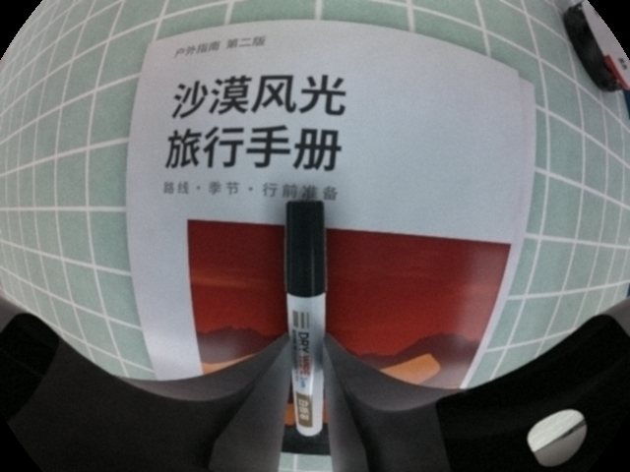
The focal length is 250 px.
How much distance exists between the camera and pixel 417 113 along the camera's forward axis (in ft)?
0.304

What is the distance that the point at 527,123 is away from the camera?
3.58 inches

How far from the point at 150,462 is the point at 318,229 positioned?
0.083m

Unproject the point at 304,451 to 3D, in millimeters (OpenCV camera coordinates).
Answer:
(-8, 168, 142)

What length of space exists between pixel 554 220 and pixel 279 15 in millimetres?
195

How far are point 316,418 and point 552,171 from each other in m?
0.199

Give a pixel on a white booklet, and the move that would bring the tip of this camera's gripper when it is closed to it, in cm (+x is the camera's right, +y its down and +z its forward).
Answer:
(503, 295), offset (11.3, -1.5, -0.1)

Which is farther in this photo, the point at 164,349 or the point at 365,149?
the point at 164,349

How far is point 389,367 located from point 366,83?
0.467 ft

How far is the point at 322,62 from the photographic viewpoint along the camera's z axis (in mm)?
89

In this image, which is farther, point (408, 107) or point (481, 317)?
point (481, 317)

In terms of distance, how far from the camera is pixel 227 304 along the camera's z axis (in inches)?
4.48

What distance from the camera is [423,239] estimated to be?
0.104m

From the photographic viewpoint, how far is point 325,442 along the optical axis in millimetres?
138

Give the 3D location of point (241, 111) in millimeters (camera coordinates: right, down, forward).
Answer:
(-32, -54, 95)

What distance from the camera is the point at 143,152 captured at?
99mm

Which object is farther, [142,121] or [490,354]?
[490,354]

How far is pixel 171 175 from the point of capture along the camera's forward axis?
3.98 inches
